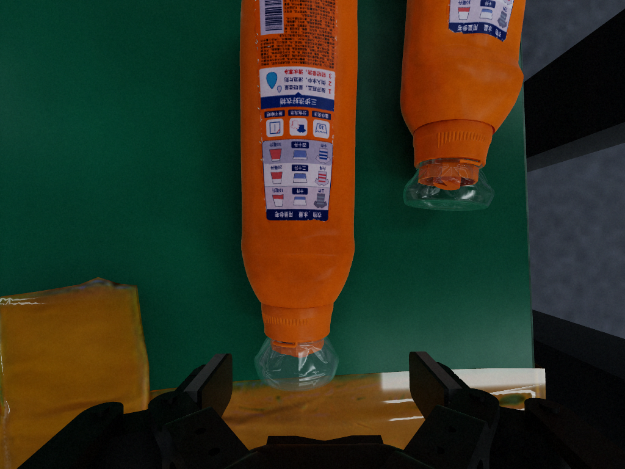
<question>Estimate the true distance between pixel (x=296, y=225) and pixel (x=551, y=168). Report lengths in inches. Leave out the unit.</question>
<answer>50.2</answer>
<question>If I'm looking through this camera, how far away is the orange bottle @ (x=307, y=228), in inches? Leave out the unit.</question>
<answer>7.6</answer>
<question>Can you tell how far pixel (x=551, y=168) is from the camera, in inches? Leave out the unit.</question>
<answer>41.8</answer>
<question>What's the distance from my viewpoint to pixel (x=296, y=225), in inches? Leave out the unit.</question>
<answer>7.6</answer>
<question>From the camera, how far is pixel (x=617, y=193), in inches? Leave out the unit.</question>
<answer>41.8</answer>
<question>If I'm looking through this camera, how far away is pixel (x=489, y=50), in inches? Leave out the unit.</question>
<answer>7.7</answer>
<question>In three-dimensional space, how far apart are the orange bottle @ (x=307, y=228) and pixel (x=214, y=258), in inches? Leave out the unit.</question>
<answer>4.3</answer>
